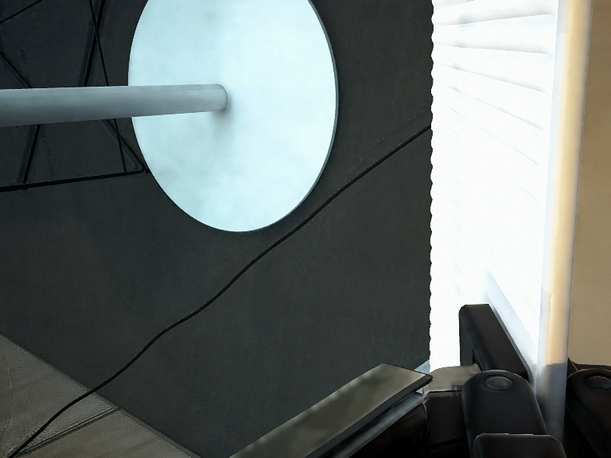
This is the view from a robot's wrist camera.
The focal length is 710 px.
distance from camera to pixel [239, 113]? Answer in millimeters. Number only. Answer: 1511
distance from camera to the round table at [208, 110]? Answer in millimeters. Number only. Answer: 1505
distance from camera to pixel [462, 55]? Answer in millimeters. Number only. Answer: 190
